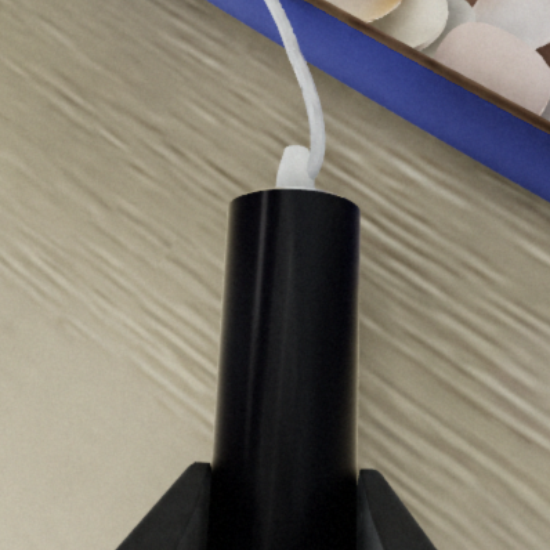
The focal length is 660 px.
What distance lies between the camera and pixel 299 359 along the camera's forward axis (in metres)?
0.10

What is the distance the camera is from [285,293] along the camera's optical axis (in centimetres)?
10.3

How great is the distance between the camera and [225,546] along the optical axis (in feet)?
0.32

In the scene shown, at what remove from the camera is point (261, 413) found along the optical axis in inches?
3.93

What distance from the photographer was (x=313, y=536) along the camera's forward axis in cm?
9.6

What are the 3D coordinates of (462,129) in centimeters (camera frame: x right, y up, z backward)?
(4.3, 3.3, -14.8)

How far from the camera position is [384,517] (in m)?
0.09

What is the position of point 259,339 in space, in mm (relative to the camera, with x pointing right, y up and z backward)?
(-2, -10, -103)

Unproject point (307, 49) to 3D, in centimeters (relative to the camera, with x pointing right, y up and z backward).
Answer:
(0.9, 5.8, -16.8)

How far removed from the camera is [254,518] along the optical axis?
0.10m

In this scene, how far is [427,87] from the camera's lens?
0.455 ft

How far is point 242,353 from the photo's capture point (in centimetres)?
10.4
